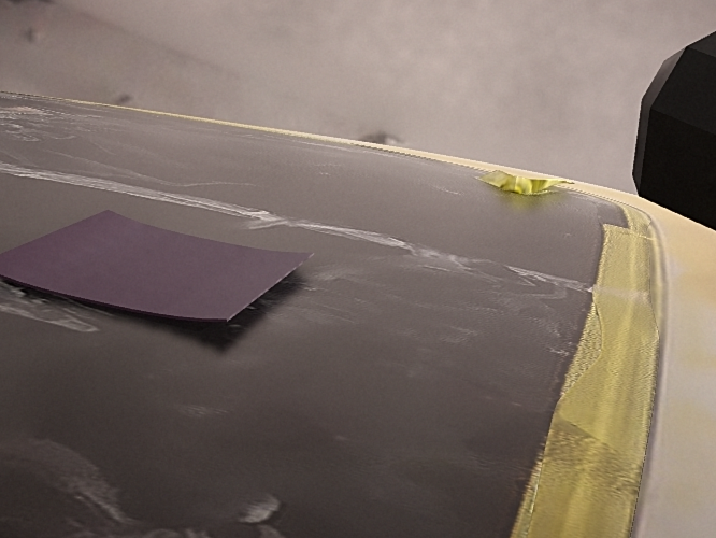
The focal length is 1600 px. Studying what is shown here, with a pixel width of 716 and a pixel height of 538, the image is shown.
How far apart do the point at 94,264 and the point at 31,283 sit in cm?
3.8

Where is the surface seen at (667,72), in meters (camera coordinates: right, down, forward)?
(0.055, -0.035, 0.289)

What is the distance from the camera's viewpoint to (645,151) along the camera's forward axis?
0.955ft

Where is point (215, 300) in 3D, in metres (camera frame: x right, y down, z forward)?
(-0.041, 0.009, 0.459)

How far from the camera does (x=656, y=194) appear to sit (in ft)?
0.962

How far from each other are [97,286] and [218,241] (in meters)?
0.093

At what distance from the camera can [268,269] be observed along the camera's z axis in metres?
0.508

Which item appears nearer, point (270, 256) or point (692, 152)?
point (692, 152)

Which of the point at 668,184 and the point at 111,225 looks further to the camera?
the point at 111,225

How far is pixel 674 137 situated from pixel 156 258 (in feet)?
0.818

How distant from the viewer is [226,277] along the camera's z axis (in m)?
0.493

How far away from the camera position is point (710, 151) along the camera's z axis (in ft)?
0.921

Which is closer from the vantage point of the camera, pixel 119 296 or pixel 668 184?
pixel 668 184

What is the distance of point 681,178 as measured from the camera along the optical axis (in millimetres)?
288

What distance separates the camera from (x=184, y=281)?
1.574 feet

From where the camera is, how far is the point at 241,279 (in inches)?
19.33

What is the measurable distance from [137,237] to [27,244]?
5.5 cm
